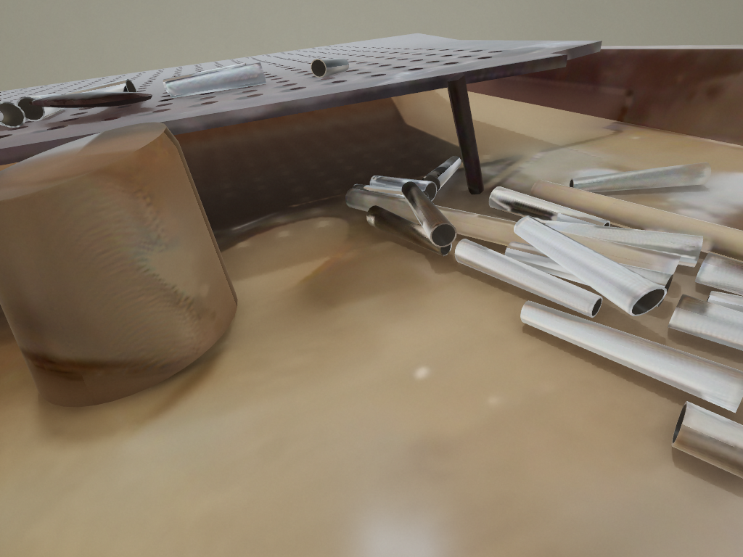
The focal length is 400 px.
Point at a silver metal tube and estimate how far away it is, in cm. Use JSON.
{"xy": [566, 296], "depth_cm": 9.5}
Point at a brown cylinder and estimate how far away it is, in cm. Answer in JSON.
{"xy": [92, 324], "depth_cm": 8.2}
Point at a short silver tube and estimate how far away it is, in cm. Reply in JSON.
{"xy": [329, 64], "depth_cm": 16.5}
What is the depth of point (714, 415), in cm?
6.2
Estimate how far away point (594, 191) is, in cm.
15.2
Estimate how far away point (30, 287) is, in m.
0.077
